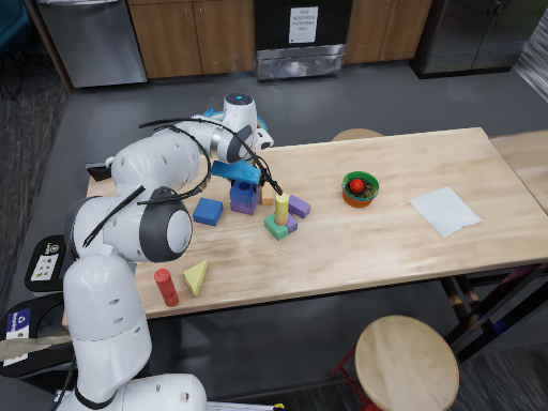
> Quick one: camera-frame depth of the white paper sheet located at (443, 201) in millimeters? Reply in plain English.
The white paper sheet located at (443, 201) is at a depth of 1291 mm.
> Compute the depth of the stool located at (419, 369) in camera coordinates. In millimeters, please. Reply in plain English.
From where the picture was taken, the stool located at (419, 369) is about 1250 mm away.
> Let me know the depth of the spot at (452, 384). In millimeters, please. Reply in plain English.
From the viewpoint of this photo, the spot at (452, 384) is 1223 mm away.
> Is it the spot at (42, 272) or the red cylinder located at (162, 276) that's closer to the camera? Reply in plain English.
Comparing the spot at (42, 272) and the red cylinder located at (162, 276), the smaller distance from the camera belongs to the red cylinder located at (162, 276).
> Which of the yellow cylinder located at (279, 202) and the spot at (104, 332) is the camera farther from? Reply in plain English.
Between the yellow cylinder located at (279, 202) and the spot at (104, 332), the greater distance from the camera belongs to the yellow cylinder located at (279, 202).
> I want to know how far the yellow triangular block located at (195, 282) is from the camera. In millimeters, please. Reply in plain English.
The camera sees the yellow triangular block located at (195, 282) at a depth of 1054 mm.
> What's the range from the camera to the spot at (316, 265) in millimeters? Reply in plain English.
The spot at (316, 265) lies at roughly 1135 mm from the camera.
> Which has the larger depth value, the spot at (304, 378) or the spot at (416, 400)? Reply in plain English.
Ranking the spot at (304, 378) and the spot at (416, 400) by depth, the farther comes out as the spot at (304, 378).
